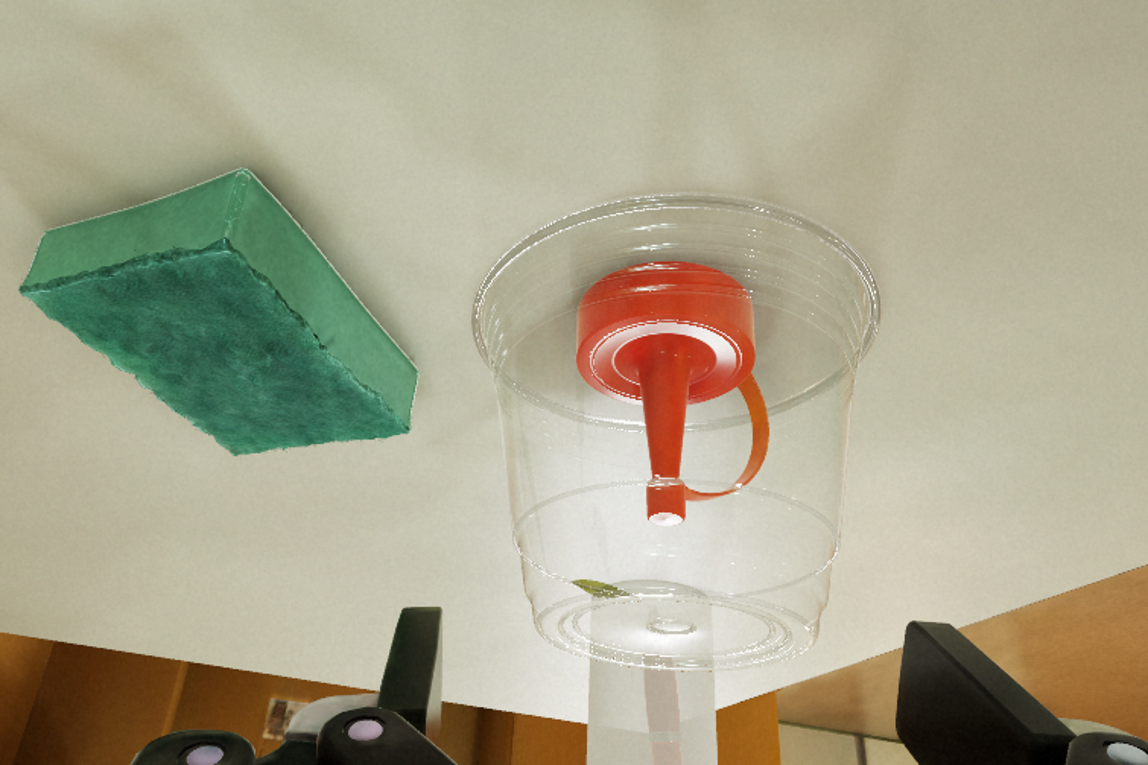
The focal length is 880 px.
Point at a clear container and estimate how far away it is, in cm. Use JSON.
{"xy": [613, 352], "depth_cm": 17.2}
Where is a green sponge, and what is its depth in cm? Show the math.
Pixel: (242, 350)
Endpoints: (108, 213), (401, 434)
Apparent size = sqrt((401 - 108)**2 + (434 - 213)**2) = 367 px
Physical size ~ 8.8 cm
Depth = focal length * physical size / apparent size = 880 * 8.8 / 367 = 21.1 cm
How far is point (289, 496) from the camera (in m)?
0.334
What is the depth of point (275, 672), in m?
0.606
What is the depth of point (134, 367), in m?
0.221
